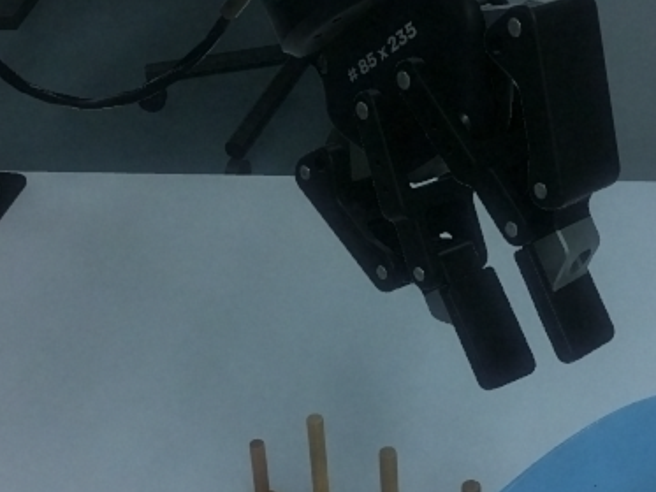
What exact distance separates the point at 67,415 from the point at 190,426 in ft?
0.267

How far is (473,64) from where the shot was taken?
0.444 metres

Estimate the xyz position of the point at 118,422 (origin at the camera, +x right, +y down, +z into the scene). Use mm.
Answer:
(-130, 110, 900)

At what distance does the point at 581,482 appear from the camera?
1.486 ft

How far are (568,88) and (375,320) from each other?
0.552 m

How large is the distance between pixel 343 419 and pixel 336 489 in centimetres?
6.2

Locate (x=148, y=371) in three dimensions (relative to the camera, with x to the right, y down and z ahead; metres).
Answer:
(-0.116, 0.081, 0.940)

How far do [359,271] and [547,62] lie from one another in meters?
0.603

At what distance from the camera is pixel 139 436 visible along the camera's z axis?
88.7cm

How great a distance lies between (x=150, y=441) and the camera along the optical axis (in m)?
0.882

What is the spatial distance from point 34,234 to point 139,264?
9.8 centimetres

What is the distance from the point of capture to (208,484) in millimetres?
847

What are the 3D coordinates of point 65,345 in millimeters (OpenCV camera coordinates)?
(-175, 66, 972)

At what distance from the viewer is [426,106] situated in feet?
1.483

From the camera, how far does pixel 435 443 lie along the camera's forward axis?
859 mm

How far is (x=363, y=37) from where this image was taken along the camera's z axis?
47.6 centimetres

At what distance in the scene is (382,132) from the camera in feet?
1.554

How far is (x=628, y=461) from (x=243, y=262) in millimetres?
596
